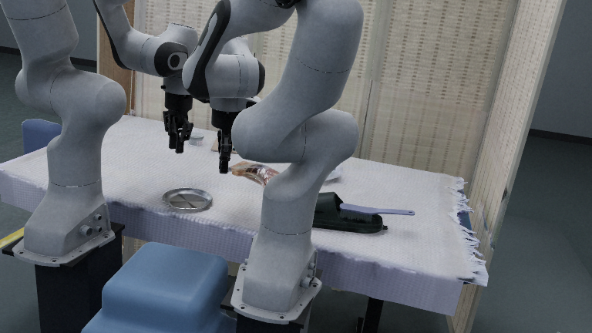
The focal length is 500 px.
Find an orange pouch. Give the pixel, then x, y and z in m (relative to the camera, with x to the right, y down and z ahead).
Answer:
[253, 169], at (-0.108, 0.009, 1.282)

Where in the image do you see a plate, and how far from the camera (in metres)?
(190, 196), 1.427 metres

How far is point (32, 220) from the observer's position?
107.3 centimetres

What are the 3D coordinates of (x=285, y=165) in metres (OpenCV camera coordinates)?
(-0.036, -0.004, 1.747)

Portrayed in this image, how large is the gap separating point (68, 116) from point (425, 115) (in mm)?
1420

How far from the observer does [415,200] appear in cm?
159.2

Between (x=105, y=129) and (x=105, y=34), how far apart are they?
1362mm

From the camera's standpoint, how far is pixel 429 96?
2.002 meters

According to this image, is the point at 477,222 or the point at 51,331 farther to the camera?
the point at 477,222

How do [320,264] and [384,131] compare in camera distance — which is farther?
[384,131]

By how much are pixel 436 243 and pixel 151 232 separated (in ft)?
2.543

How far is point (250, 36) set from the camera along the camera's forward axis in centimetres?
196.3

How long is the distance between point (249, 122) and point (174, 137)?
0.578 m

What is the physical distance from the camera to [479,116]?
2018 millimetres

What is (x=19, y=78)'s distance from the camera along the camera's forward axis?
1043mm

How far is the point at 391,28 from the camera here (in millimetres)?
1917

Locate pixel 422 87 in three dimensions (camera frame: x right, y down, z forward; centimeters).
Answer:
(50.7, -31.6, 199.0)

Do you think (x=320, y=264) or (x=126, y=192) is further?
(x=126, y=192)

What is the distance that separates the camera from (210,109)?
2066mm
